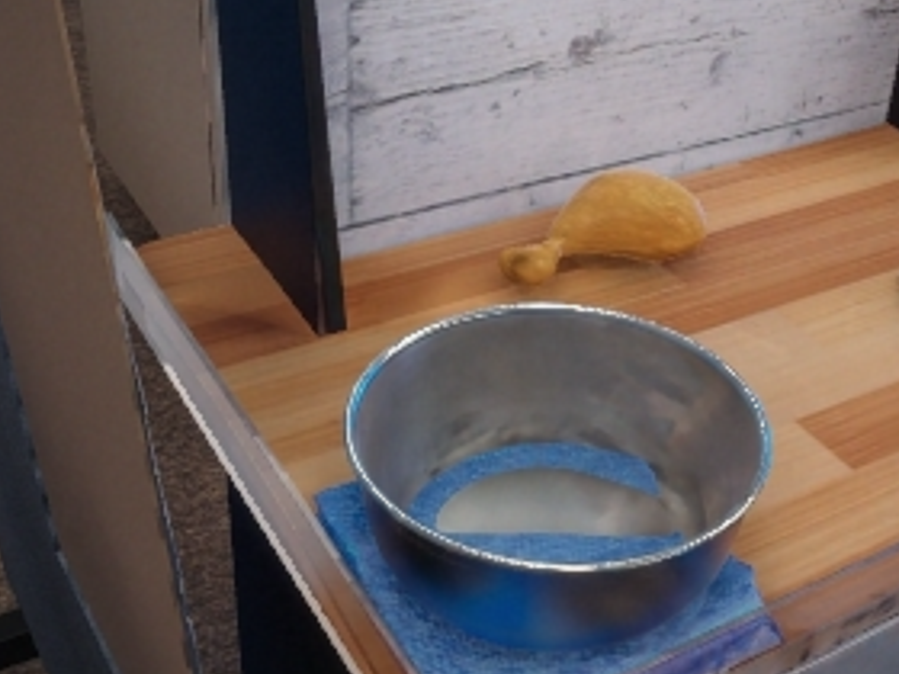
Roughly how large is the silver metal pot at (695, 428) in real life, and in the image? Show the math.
True size ≈ 11.0 cm
Opposite edges: (356, 476), (766, 476)
Apparent size = 766 - 356 = 410 px
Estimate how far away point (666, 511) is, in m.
0.40
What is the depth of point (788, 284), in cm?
53.9
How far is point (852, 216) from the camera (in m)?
0.59
